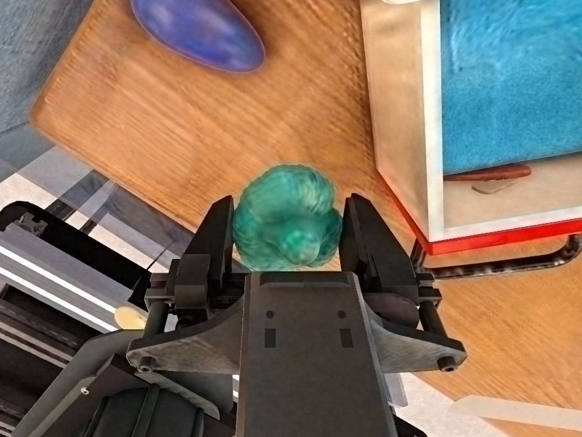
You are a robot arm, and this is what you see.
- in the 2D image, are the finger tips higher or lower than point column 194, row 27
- lower
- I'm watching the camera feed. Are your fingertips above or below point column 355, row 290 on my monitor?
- above
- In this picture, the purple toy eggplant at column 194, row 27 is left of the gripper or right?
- left
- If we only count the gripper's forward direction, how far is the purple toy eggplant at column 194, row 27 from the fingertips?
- 62mm
